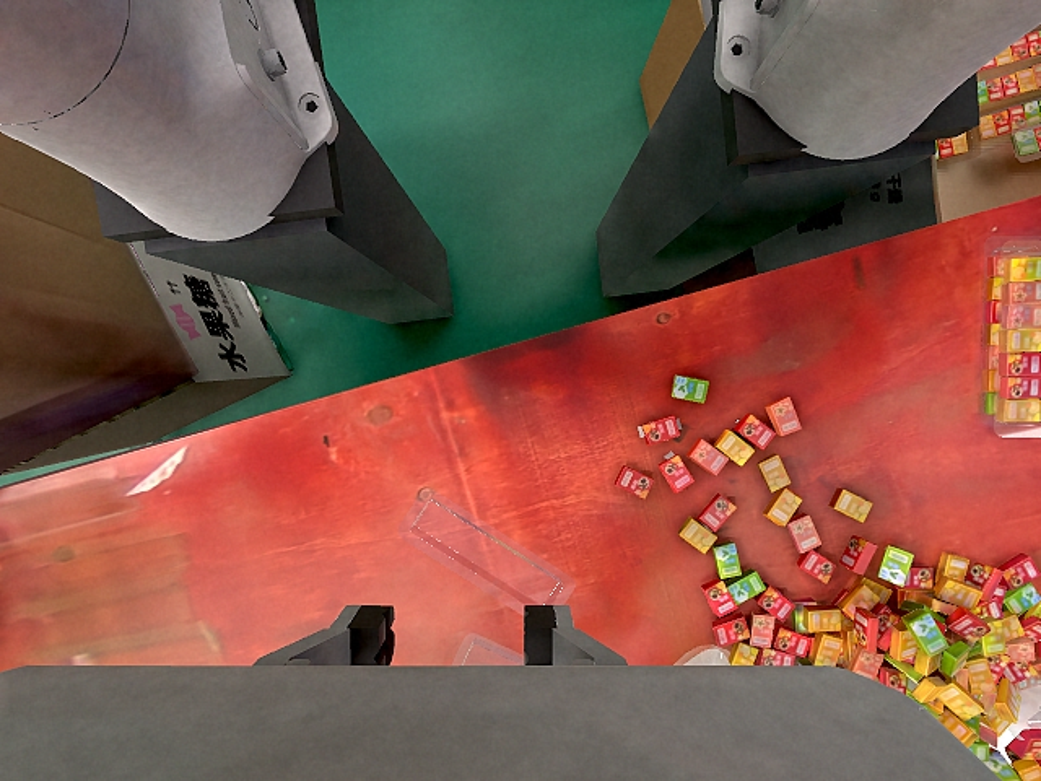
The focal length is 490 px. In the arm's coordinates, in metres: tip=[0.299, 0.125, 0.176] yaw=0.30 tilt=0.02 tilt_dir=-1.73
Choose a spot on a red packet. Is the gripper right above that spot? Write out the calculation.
Red packet: at (866, 635)
Spot straight below the gripper: (497, 473)
Offset right in the picture ~ 0.268 m
Offset up in the picture ~ -0.109 m
Picture right, in the arm's axes = (cos(yaw), sin(yaw)) = (cos(0.30), sin(0.30)) = (0.955, 0.296)
Picture up, in the arm's axes = (-sin(yaw), cos(yaw)) = (-0.296, 0.955)
Move = offset right * picture right + offset up * picture up = 0.268 * (0.955, 0.296) + (-0.109) * (-0.296, 0.955) = (0.288, -0.025) m
Goal = tip + move = (0.299, 0.125) + (0.288, -0.025) = (0.587, 0.100) m
Length of the move = sqrt(0.288**2 + (-0.025)**2) = 0.289 m
Lined up (within 0.02 m)? 0.289 >= 0.02, so no
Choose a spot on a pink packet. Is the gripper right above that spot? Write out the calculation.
Pink packet: at (703, 454)
Spot straight below the gripper: (497, 473)
Offset right in the picture ~ 0.156 m
Offset up in the picture ~ 0.018 m
Picture right, in the arm's axes = (cos(yaw), sin(yaw)) = (cos(0.30), sin(0.30)) = (0.955, 0.296)
Picture up, in the arm's axes = (-sin(yaw), cos(yaw)) = (-0.296, 0.955)
Move = offset right * picture right + offset up * picture up = 0.156 * (0.955, 0.296) + 0.018 * (-0.296, 0.955) = (0.144, 0.063) m
Goal = tip + move = (0.299, 0.125) + (0.144, 0.063) = (0.443, 0.188) m
Length of the move = sqrt(0.144**2 + 0.063**2) = 0.157 m
Lined up (within 0.02 m)? 0.157 >= 0.02, so no
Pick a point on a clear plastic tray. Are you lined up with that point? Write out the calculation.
Clear plastic tray: at (454, 550)
Spot straight below the gripper: (497, 473)
Offset right in the picture ~ -0.033 m
Offset up in the picture ~ -0.061 m
Picture right, in the arm's axes = (cos(yaw), sin(yaw)) = (cos(0.30), sin(0.30)) = (0.955, 0.296)
Picture up, in the arm's axes = (-sin(yaw), cos(yaw)) = (-0.296, 0.955)
Move = offset right * picture right + offset up * picture up = -0.033 * (0.955, 0.296) + (-0.061) * (-0.296, 0.955) = (-0.013, -0.068) m
Goal = tip + move = (0.299, 0.125) + (-0.013, -0.068) = (0.286, 0.057) m
Length of the move = sqrt((-0.013)**2 + (-0.068)**2) = 0.069 m
Lined up (within 0.02 m)? 0.069 >= 0.02, so no
